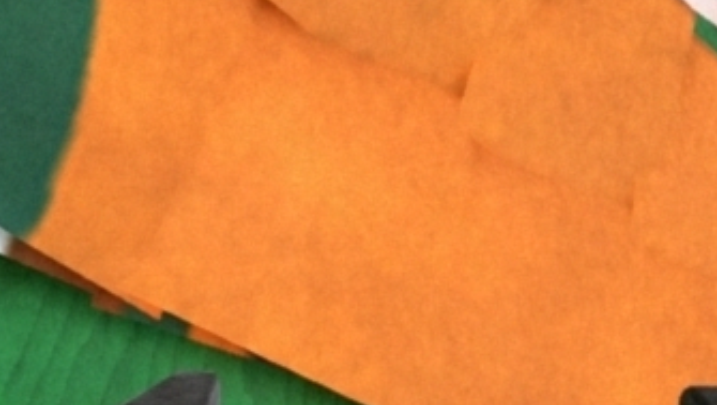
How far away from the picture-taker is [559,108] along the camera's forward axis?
0.998 feet

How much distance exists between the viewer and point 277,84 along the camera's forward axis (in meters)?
0.249

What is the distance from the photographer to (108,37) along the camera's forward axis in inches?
8.60

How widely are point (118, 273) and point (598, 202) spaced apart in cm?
15.0

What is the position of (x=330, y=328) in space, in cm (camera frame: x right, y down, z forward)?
(-0.6, 2.7, 23.4)

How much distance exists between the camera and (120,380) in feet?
0.686

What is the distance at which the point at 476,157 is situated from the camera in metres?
0.285

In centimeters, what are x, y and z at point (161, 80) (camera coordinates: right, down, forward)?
(-4.0, -2.5, 22.6)

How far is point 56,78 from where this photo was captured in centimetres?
20.8

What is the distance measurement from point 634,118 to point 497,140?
5.8cm

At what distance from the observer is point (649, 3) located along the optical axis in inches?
13.21

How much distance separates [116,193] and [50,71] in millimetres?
26

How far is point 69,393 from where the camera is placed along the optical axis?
0.202 metres

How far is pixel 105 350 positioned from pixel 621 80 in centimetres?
18.0

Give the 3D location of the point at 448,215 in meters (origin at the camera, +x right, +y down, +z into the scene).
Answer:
(0.022, 0.003, 0.268)

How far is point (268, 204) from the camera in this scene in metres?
0.236

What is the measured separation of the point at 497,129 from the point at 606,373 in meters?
0.068

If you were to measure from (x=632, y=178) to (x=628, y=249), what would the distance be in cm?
2.4
